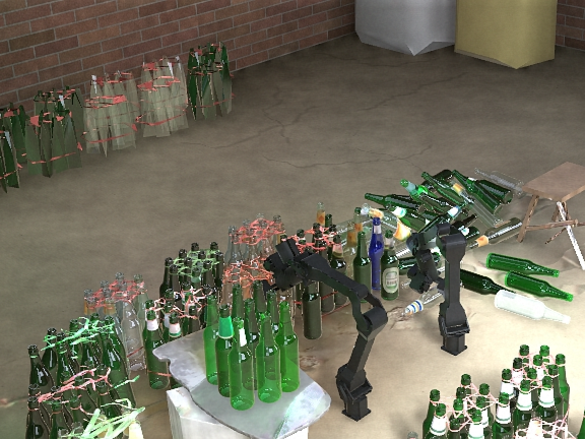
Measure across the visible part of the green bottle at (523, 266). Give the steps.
Physical size ~ 26.8 cm
Edge pixels: (486, 260), (559, 273)
Size in pixels = sqrt((559 - 486)**2 + (273 - 260)**2) = 74 px
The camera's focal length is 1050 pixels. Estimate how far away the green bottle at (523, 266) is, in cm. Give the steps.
Distance from the camera = focal length * physical size / size in pixels = 1050 * 26.8 / 74 = 380.3 cm
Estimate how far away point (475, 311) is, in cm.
363.0
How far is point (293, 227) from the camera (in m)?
4.252
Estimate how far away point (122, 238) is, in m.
4.203
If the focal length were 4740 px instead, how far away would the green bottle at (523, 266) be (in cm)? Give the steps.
Distance from the camera = focal length * physical size / size in pixels = 4740 * 26.8 / 74 = 1716.6 cm
